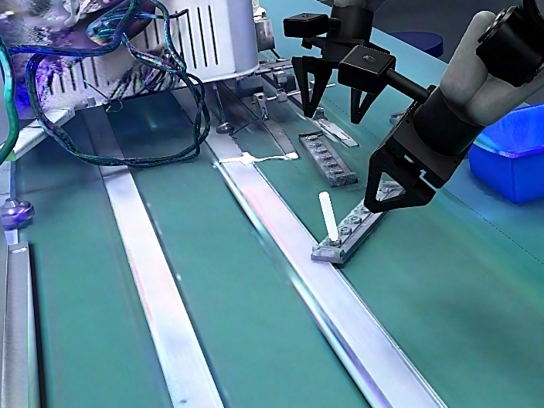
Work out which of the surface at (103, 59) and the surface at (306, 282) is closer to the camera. The surface at (306, 282).
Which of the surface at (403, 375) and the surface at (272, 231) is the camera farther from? The surface at (272, 231).
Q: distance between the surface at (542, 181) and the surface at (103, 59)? 27.5 in.
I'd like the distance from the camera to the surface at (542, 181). 44.8 in.
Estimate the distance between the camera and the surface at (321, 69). 49.6 in.
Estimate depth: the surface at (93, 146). 62.9 in.
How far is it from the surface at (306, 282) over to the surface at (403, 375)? 8.6 in.
